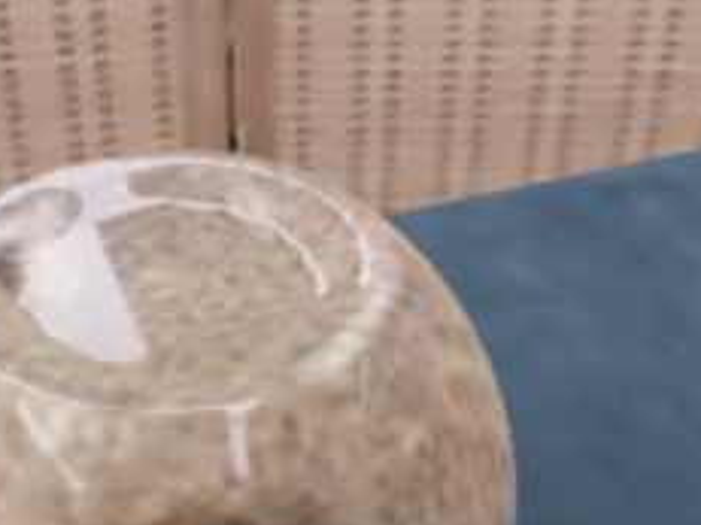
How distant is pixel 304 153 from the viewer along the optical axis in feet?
2.953

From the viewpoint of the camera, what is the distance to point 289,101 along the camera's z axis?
34.51 inches

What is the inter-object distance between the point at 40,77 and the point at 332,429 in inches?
28.94

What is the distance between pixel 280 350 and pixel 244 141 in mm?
734

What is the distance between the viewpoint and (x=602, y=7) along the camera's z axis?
0.855 metres

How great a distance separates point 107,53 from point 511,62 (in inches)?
10.96

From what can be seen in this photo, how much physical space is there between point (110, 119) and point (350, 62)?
0.564 feet

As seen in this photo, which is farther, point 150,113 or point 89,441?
point 150,113

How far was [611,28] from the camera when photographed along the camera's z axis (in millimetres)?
864

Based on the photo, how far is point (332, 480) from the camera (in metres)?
0.137

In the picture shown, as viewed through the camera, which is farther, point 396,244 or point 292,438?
point 396,244

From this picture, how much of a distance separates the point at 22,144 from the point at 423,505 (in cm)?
75.4

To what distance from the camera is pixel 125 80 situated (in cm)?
84.5

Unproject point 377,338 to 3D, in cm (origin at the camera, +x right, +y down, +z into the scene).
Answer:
(0.3, 0.9, 14.6)

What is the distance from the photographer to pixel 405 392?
145mm

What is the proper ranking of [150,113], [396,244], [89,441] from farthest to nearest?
[150,113]
[396,244]
[89,441]

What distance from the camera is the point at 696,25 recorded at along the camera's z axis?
868mm

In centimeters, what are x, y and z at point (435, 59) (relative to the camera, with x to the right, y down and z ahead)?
(5.8, -14.1, 86.7)

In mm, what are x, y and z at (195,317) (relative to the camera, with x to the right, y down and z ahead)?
(-19, 7, 152)

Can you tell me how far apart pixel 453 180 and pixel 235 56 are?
190 millimetres

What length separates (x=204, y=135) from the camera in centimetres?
87.4

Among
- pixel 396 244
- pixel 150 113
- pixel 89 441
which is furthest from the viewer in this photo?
pixel 150 113
